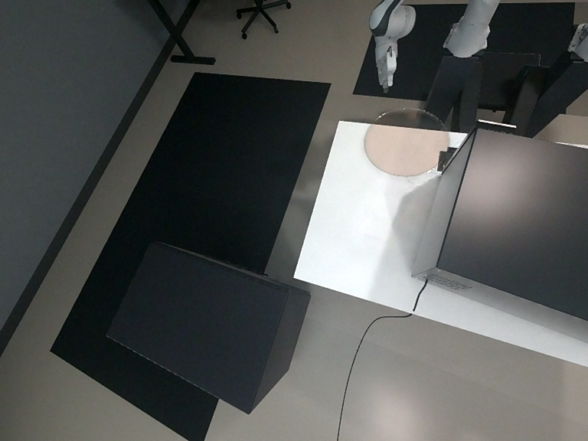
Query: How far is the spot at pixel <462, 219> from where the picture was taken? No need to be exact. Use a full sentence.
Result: The spot at pixel <462, 219> appears at a camera distance of 0.7 m.
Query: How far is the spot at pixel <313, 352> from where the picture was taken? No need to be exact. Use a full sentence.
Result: The spot at pixel <313, 352> appears at a camera distance of 1.6 m.
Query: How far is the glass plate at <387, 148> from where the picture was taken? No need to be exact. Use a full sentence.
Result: The glass plate at <387, 148> appears at a camera distance of 1.1 m.
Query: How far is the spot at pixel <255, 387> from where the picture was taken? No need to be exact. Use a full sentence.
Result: The spot at pixel <255, 387> appears at a camera distance of 1.0 m.
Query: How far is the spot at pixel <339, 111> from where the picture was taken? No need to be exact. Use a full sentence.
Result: The spot at pixel <339, 111> appears at a camera distance of 2.2 m.
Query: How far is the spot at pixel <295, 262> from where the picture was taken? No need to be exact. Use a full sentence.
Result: The spot at pixel <295, 262> appears at a camera distance of 1.8 m.
